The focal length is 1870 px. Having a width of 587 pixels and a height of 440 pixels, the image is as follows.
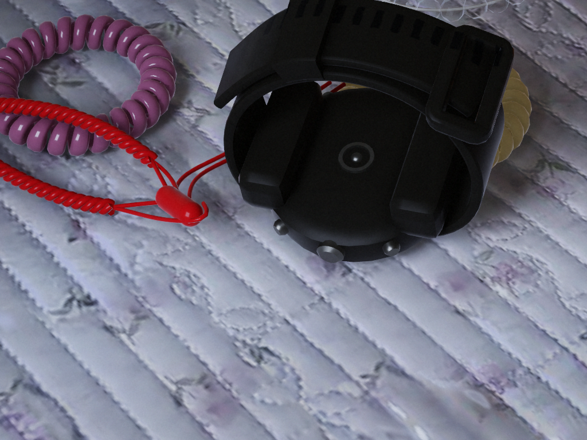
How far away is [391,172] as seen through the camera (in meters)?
0.476

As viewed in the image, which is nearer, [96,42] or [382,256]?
[382,256]

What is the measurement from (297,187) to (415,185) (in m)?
0.032

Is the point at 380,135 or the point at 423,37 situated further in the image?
the point at 380,135

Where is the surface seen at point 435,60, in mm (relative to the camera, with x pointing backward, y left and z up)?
(-444, -34, 38)

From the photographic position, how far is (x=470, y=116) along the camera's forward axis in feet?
1.477

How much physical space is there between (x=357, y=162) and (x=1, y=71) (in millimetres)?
108

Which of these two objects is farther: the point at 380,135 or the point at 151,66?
the point at 151,66

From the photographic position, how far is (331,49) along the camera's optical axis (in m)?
0.446

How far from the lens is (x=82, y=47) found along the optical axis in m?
0.535

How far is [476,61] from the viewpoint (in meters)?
0.447

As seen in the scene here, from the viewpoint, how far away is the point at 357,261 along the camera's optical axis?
476 millimetres

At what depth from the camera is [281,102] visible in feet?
1.586

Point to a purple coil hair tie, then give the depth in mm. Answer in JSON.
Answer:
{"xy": [140, 115], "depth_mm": 506}

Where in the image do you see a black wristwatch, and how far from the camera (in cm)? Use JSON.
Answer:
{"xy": [335, 195], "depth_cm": 47.4}

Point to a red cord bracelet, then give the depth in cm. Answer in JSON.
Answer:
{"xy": [177, 209], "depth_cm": 46.8}

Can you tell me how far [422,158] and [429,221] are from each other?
17mm

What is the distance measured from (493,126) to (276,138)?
64mm

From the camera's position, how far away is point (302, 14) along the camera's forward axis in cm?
45.3

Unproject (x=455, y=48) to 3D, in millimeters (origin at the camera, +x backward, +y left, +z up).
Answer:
(-445, -38, 41)
